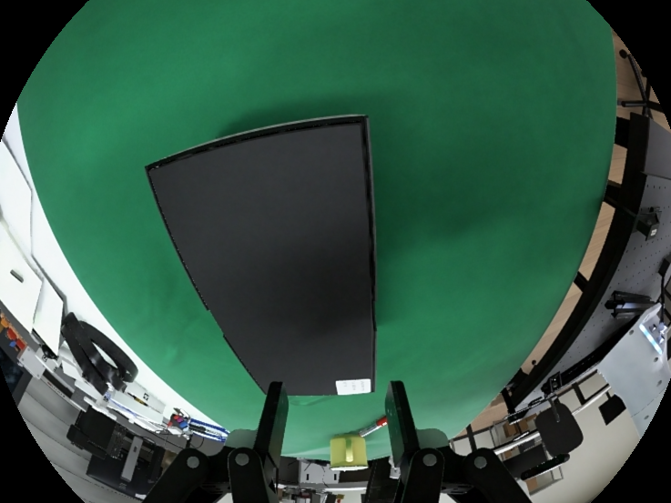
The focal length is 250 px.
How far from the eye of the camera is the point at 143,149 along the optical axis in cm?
14.4

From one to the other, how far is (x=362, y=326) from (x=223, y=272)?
3.16 inches

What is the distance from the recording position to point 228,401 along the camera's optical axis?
0.379m

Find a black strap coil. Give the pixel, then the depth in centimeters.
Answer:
(94, 361), 28.6 centimeters

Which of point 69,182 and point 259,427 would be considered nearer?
point 259,427

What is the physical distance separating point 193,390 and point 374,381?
1.310ft

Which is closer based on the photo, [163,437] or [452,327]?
[452,327]

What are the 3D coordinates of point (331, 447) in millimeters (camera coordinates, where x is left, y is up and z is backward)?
(10, -470, -454)

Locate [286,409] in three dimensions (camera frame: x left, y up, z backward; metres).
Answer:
(0.024, -0.077, -0.100)

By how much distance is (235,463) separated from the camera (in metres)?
0.056

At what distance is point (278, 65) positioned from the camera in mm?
122

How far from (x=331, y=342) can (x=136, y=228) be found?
211mm

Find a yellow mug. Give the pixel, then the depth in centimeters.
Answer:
[343, 457], 41.8 centimeters

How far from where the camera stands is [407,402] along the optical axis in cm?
8.6

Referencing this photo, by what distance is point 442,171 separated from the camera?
159 millimetres

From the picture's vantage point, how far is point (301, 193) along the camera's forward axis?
92 millimetres

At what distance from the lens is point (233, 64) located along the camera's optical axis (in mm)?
118

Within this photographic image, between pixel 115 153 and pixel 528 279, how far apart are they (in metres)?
0.436

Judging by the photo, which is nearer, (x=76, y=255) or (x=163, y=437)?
(x=76, y=255)
